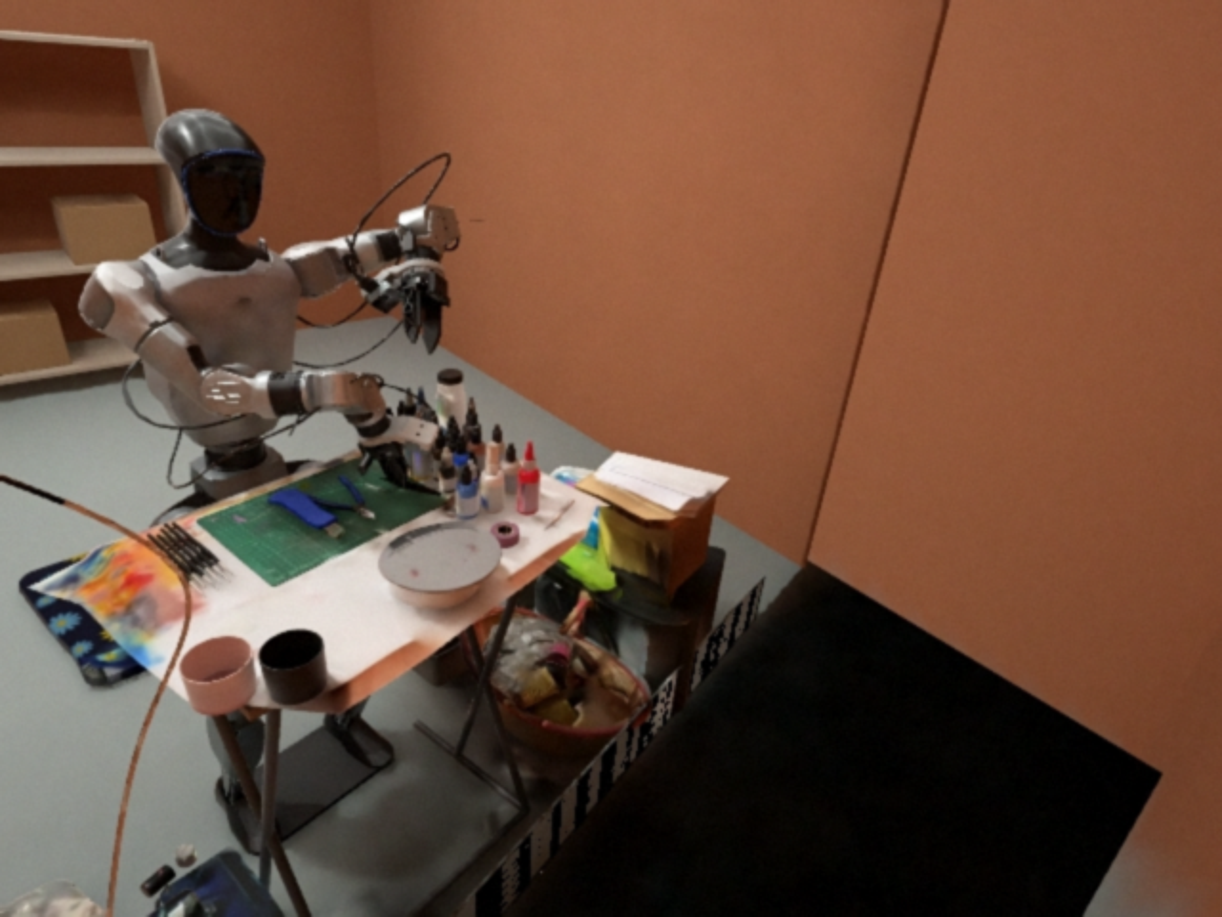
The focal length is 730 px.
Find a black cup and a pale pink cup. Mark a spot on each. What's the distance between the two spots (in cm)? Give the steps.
Black cup: pixel (300, 661), depth ≈ 84.6 cm
Pale pink cup: pixel (218, 673), depth ≈ 82.5 cm
Difference in the image plane ≈ 8.4 cm
Depth difference = 84.6 − 82.5 = 2.1 cm
Total distance = √(difference in the image plane² + depth difference²) = √(8.4² + 2.1²) = 8.7 cm
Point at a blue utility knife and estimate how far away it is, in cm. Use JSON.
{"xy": [296, 507], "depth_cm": 110.1}
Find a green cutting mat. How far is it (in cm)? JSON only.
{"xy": [272, 556], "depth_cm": 101.7}
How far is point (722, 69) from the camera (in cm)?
208.6
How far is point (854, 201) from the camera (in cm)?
189.0
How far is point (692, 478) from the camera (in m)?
1.577
